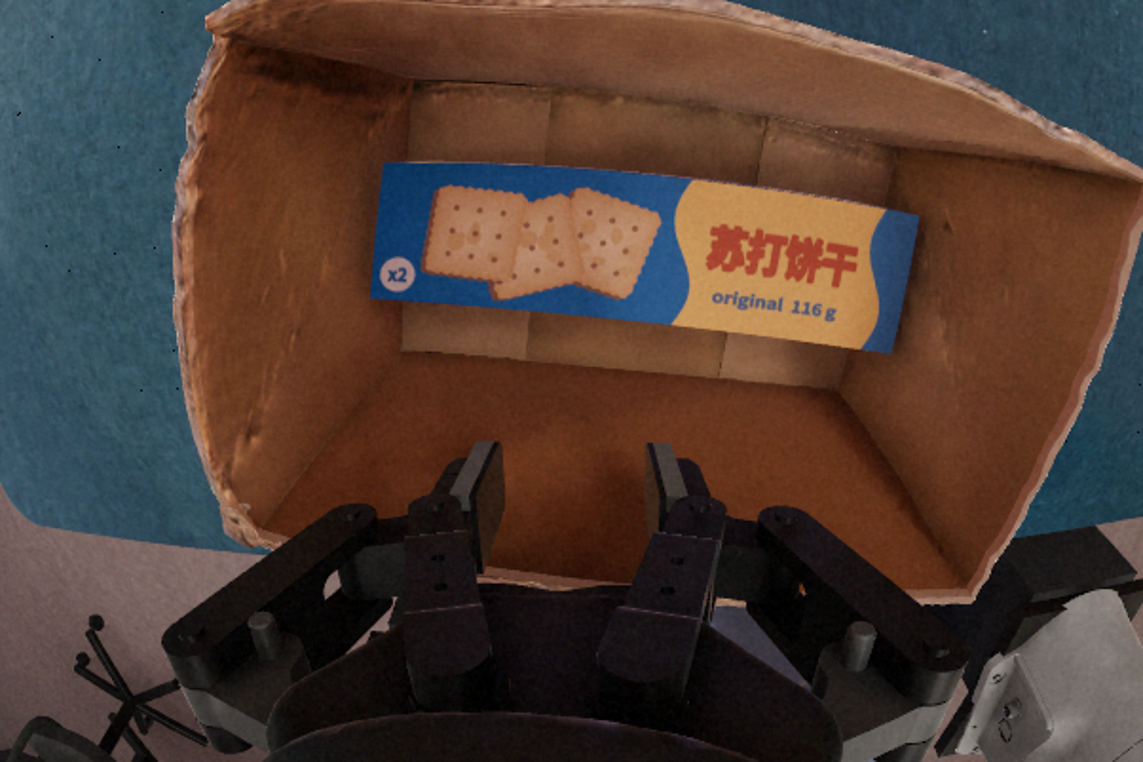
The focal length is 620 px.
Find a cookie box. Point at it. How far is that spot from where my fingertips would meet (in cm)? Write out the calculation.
Where the fingertips would meet: at (573, 480), depth ≈ 17.2 cm
Cookie box: at (809, 244), depth ≈ 22.6 cm
Ahead = object depth - fingertip depth = 22.6 - 17.2 = 5.4 cm
Right of the fingertips ≈ 9.0 cm
Down from the fingertips ≈ -8.3 cm
Distance = sqrt(ahead^2 + right^2 + down^2) = sqrt(5.4^2 + 9.0^2 + (-8.3)^2) = 13.4 cm
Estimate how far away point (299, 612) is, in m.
0.102
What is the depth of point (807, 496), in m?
0.215
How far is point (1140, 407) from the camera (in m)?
0.319
